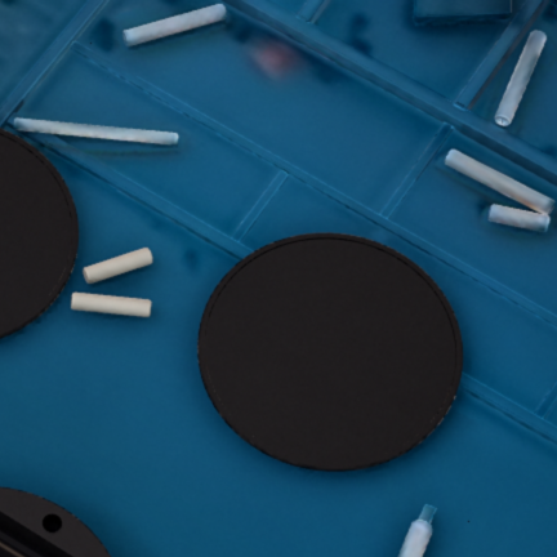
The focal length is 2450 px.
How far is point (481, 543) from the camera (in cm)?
60.0
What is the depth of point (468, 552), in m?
0.599
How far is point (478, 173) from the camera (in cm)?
64.0
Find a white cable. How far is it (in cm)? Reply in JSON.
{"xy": [417, 551], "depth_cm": 59.3}
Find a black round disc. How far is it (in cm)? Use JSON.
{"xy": [342, 352], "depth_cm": 61.9}
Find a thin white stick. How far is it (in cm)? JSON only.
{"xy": [98, 130], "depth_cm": 64.9}
